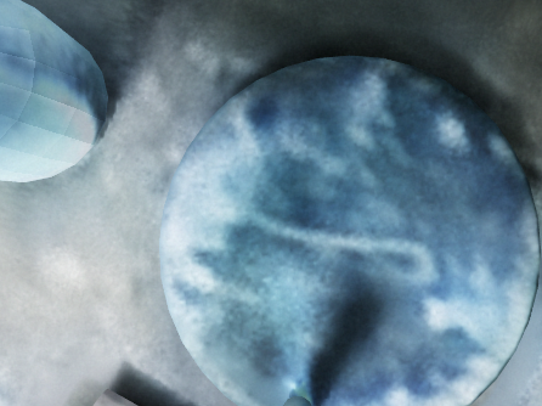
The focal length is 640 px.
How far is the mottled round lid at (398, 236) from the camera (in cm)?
16.3
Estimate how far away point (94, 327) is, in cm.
18.1
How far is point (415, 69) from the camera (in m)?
0.165
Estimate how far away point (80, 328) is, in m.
0.181
